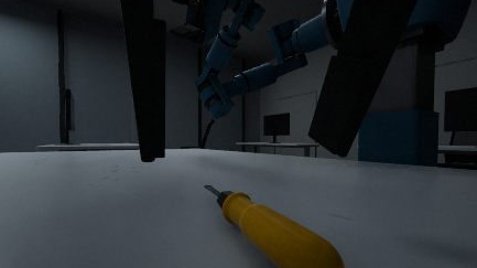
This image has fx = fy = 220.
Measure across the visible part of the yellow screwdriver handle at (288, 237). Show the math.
True size ≈ 1.7 cm
Endpoints: (269, 259), (299, 225)
Apparent size = √((299 - 269)² + (259 - 225)²) = 45 px
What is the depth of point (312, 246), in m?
0.070
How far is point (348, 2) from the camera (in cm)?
58.4
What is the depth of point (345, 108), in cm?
9.4
